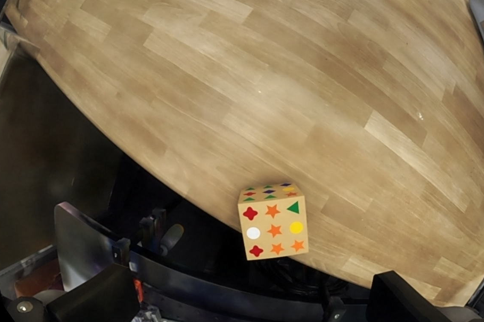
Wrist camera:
Say whether the patterned cube at x=264, y=222 is less than 21 centimeters from the pincer tips. Reply YES or NO.
Answer: YES
How far does the hand need to go straight ahead to be even with the surface at x=136, y=149?
Answer: 14.9 centimeters
so is the surface at x=447, y=278 left of the tool tip or what
Reply YES or NO.
Answer: NO
Which way should you move, and how far in each direction, so you point directly at the surface at x=333, y=4?
Answer: 9.1 centimeters to the right, then 24.2 centimeters up
